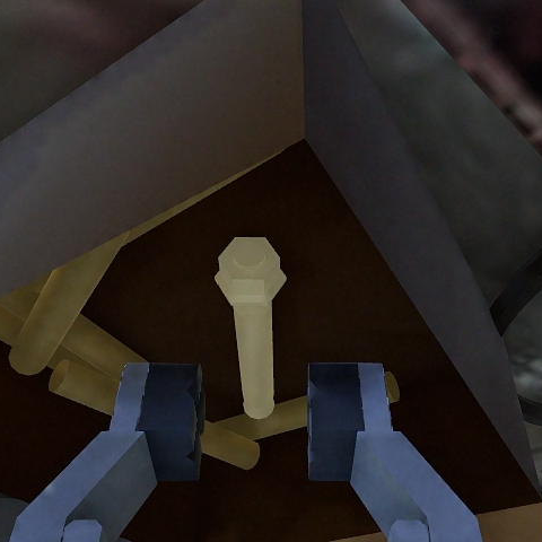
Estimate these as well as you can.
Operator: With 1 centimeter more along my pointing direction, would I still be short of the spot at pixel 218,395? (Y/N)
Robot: Y
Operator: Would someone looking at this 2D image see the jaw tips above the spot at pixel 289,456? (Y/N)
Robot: Y
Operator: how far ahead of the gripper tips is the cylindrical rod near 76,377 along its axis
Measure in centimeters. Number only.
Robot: 0.6
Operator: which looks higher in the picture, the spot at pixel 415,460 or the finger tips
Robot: the finger tips
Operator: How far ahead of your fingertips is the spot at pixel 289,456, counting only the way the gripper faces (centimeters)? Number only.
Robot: 1.3
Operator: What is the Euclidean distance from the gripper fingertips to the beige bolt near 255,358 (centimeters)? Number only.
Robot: 1.0
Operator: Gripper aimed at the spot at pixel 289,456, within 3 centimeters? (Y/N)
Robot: N
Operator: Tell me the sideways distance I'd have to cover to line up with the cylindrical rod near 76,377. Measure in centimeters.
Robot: left 4.0
